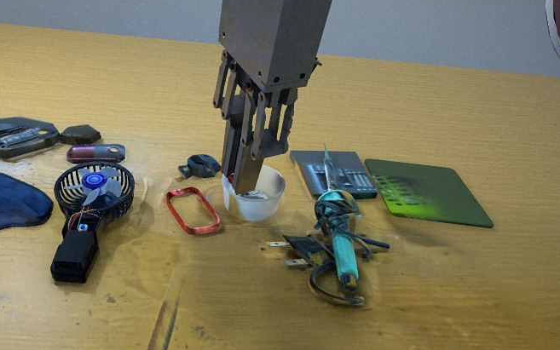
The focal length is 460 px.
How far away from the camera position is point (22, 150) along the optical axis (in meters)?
0.52

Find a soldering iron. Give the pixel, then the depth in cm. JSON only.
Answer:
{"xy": [313, 253], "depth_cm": 43.5}

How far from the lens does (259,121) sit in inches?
14.11

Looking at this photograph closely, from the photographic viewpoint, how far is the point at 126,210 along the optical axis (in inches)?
17.97

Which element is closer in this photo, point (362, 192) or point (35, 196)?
point (35, 196)

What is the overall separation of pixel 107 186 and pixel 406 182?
355 millimetres

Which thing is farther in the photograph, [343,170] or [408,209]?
[343,170]

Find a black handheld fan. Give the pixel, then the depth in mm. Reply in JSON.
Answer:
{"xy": [79, 264], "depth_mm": 378}

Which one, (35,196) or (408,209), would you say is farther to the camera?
(408,209)

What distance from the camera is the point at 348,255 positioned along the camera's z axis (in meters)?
0.43

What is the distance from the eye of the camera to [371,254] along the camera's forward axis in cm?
45.5

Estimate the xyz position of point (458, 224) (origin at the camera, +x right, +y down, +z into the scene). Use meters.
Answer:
(0.205, 0.057, 0.528)

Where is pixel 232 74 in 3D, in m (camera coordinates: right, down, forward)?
(-0.040, -0.085, 0.381)

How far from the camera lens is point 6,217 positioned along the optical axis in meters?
0.43

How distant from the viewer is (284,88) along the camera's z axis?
0.35 metres

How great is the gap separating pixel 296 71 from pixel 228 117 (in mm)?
99

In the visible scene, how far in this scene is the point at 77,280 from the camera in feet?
1.26

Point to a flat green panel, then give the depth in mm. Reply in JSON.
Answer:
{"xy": [407, 186], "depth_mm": 572}

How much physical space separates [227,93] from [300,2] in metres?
0.12

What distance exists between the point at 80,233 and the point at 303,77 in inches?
9.46
